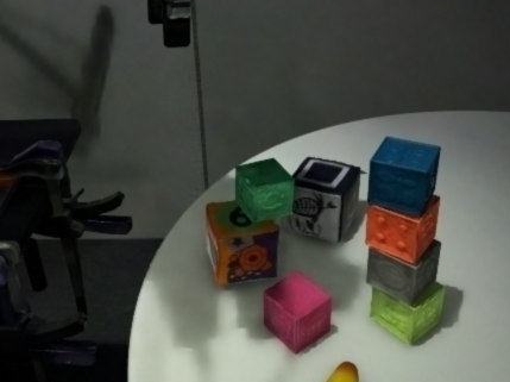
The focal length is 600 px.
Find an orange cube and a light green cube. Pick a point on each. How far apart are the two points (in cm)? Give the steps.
Orange cube: at (395, 226), depth ≈ 60.7 cm
Light green cube: at (420, 323), depth ≈ 64.7 cm
Offset across the image ≈ 11.8 cm
Depth offset = 64.7 − 60.7 = 4.0 cm
Straight-line distance = √(offset across the image² + depth offset²) = √(11.8² + 4.0²) = 12.5 cm
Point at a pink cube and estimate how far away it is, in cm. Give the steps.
Location: (297, 323)
Edges: (277, 282), (317, 340)
Size in pixels = √((317 − 277)² + (340 − 282)²) = 70 px
Real size ≈ 7.5 cm
Distance = focal length × real size ÷ size in pixels = 600 × 7.5 ÷ 70 = 64.3 cm
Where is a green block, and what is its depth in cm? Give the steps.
Location: (266, 185)
Edges: (259, 160), (270, 218)
Size in pixels = √((270 − 259)² + (218 − 160)²) = 59 px
Real size ≈ 7.4 cm
Distance = focal length × real size ÷ size in pixels = 600 × 7.4 ÷ 59 = 75.3 cm
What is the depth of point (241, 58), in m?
1.66
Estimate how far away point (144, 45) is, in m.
1.67
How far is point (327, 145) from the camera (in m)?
1.02
